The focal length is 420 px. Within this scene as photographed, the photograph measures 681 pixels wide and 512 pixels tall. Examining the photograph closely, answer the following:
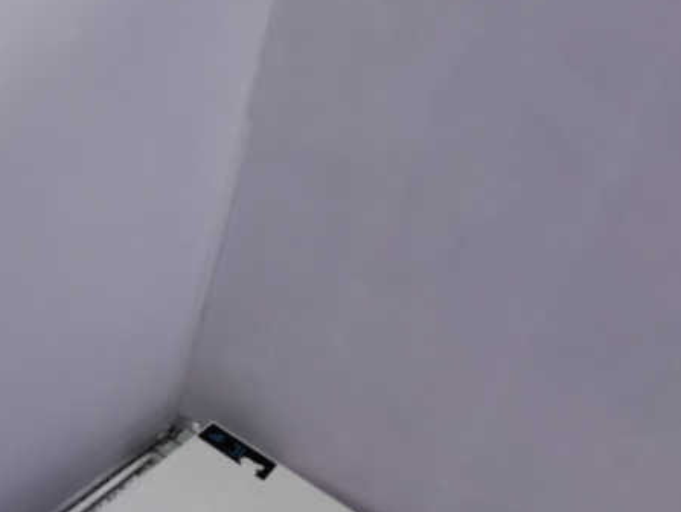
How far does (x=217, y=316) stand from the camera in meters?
0.618

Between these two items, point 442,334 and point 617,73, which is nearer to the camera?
point 617,73

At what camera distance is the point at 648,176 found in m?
0.404

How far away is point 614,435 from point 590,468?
0.048 meters

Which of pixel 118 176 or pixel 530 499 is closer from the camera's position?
pixel 118 176

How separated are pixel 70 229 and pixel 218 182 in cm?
20.2

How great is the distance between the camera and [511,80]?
0.430 meters

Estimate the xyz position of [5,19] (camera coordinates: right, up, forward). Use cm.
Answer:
(-21.4, 15.1, 26.6)

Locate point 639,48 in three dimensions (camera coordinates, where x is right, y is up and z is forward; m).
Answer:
(0.276, 0.193, 0.389)

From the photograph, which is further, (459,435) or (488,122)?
(459,435)

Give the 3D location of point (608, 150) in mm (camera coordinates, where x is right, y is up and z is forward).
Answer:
(261, 104, 412)

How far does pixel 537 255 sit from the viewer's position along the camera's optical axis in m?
0.451

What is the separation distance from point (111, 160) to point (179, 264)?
18.1 cm

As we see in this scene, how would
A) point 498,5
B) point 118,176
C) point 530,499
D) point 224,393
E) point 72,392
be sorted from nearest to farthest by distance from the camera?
point 118,176, point 498,5, point 72,392, point 530,499, point 224,393

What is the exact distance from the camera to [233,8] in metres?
0.445

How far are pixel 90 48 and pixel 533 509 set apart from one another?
641 millimetres

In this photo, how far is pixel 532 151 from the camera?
0.435m

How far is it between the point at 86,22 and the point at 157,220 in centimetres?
20.6

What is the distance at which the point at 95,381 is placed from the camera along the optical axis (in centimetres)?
48.0

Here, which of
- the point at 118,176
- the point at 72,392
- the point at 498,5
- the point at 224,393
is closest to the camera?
the point at 118,176

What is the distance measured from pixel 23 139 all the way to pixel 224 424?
19.14 inches

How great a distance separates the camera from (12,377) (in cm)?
37.9

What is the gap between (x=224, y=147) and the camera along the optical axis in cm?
52.5
